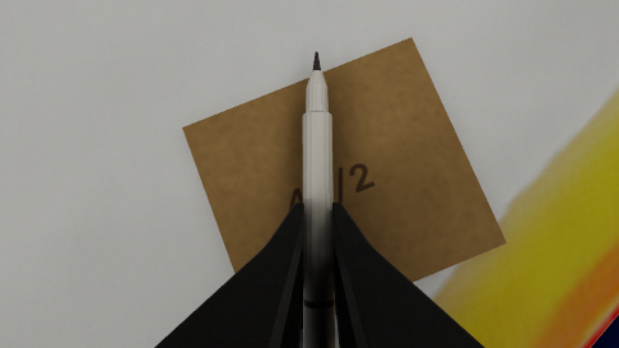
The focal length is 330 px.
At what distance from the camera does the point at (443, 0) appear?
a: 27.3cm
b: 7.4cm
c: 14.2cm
c
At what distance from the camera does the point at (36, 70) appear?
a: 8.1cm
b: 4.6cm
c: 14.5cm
c
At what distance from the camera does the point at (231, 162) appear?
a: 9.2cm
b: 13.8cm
b
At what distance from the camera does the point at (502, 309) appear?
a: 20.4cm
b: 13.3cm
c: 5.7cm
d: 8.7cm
b
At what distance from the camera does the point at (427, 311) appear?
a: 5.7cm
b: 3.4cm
a
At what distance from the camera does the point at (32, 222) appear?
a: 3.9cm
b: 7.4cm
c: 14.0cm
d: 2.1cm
c
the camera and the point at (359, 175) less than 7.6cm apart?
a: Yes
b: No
b
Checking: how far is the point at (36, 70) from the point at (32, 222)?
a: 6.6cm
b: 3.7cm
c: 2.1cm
a
